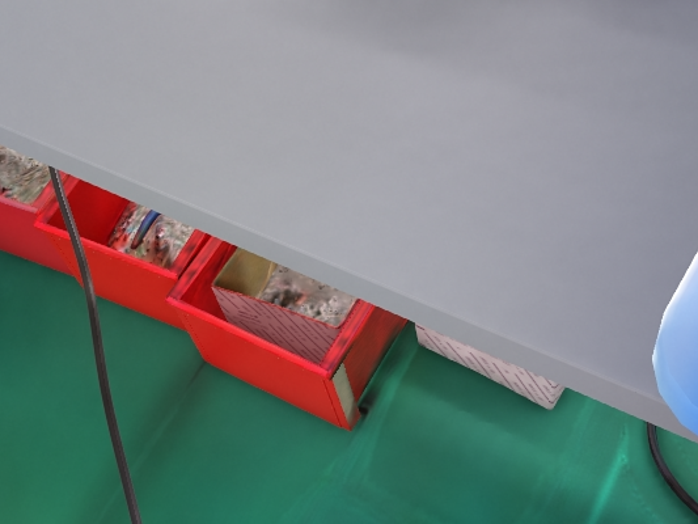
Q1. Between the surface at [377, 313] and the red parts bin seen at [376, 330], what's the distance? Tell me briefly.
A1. Looks like 2.0 cm.

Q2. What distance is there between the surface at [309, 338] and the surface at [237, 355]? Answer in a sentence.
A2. I'd say 6.7 cm.

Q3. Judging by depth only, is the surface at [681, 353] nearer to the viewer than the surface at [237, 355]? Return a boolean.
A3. True

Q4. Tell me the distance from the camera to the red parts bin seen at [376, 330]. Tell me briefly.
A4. Maybe 80.6 cm.

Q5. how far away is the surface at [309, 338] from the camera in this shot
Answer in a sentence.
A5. It's 78.6 cm away.

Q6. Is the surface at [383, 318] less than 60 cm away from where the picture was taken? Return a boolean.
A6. False

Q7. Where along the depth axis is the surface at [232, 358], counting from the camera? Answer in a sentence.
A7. I'd estimate 82.0 cm.

